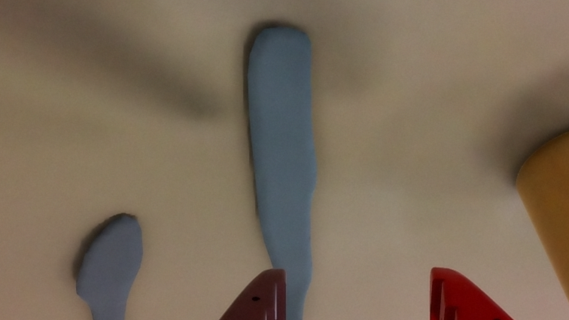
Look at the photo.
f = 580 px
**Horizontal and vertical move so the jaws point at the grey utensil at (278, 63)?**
Left 0.015 metres; up 0.045 metres.

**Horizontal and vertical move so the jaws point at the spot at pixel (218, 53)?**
Left 0.029 metres; up 0.047 metres.

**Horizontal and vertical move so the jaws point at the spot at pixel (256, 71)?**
Left 0.020 metres; up 0.043 metres.

